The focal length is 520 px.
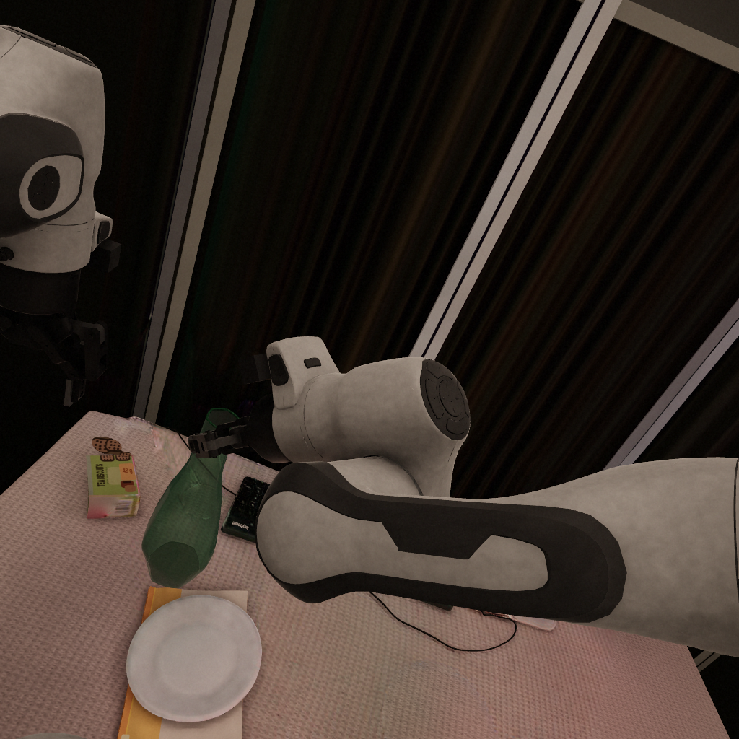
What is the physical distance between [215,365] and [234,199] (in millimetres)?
412

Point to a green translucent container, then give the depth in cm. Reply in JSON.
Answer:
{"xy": [172, 561], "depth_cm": 67.1}

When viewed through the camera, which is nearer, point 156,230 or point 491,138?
point 491,138

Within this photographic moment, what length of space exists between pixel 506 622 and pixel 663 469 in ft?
2.69

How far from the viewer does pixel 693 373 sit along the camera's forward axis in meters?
1.11

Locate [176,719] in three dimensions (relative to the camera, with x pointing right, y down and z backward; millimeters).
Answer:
(-238, 430, -644)

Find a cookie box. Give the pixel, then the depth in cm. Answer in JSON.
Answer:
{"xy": [123, 480], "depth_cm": 88.0}

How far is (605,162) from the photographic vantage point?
1007 mm

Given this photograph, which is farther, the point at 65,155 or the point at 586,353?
the point at 586,353

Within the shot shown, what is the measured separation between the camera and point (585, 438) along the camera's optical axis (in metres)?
1.25

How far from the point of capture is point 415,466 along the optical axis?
0.43 m

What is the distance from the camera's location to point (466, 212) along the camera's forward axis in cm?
109.2

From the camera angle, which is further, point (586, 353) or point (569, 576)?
point (586, 353)

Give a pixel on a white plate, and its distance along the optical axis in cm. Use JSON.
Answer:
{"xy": [211, 660], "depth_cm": 72.7}

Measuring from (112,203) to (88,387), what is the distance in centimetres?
46.8

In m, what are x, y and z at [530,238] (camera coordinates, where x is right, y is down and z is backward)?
(0.338, -0.274, -1.095)

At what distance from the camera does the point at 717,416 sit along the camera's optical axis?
1.16m

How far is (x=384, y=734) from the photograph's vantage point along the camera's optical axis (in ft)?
2.45

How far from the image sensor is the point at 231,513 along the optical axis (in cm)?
94.9

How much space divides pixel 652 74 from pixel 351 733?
118.2cm
